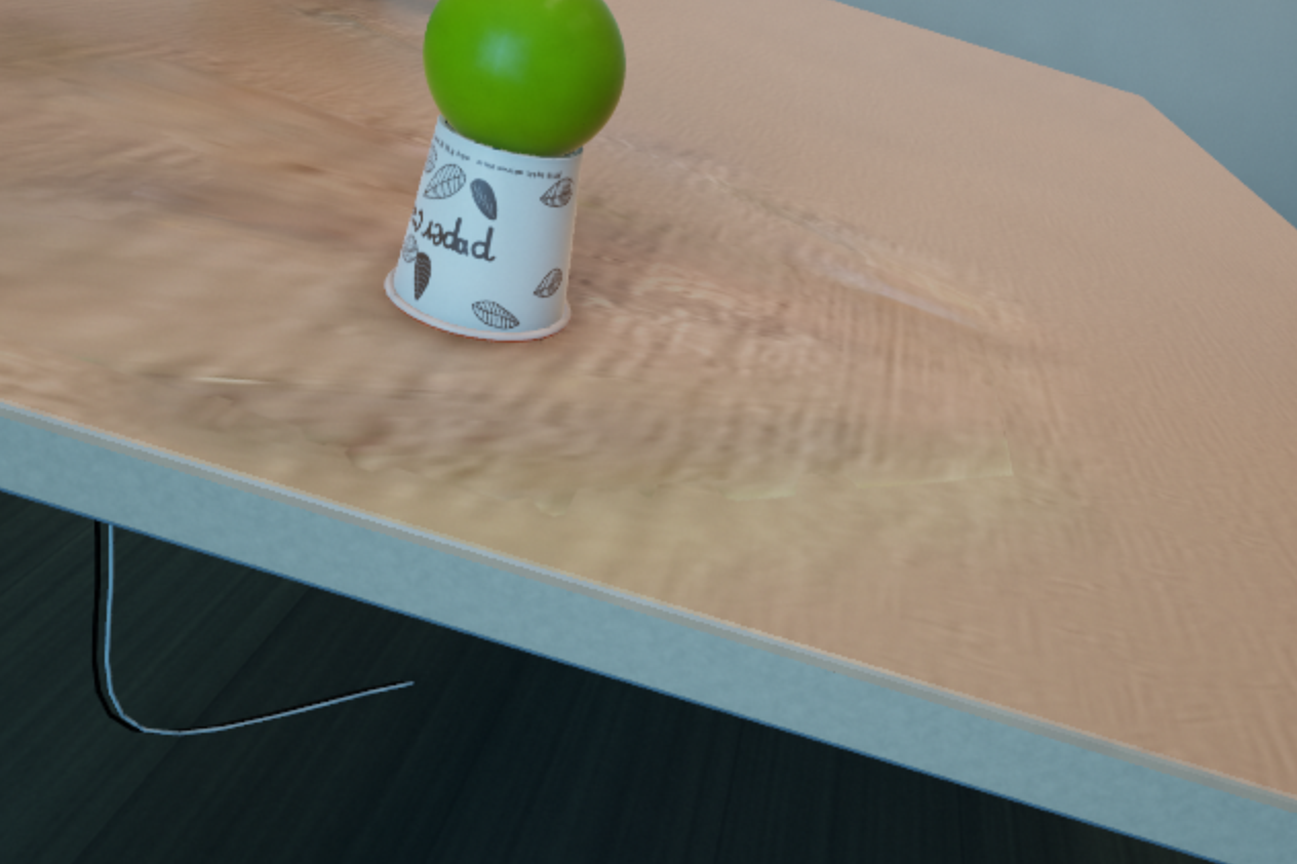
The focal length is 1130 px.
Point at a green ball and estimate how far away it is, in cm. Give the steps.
Location: (505, 60)
Endpoints: (425, 35), (625, 75)
Size in the image = √((625 − 425)² + (75 − 35)²) = 204 px
Physical size ≈ 6.0 cm
Depth = focal length × physical size / size in the image = 1130 × 6.0 / 204 = 33.2 cm
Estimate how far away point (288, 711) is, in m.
1.137
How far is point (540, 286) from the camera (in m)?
0.367
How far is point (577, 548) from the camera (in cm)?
27.7
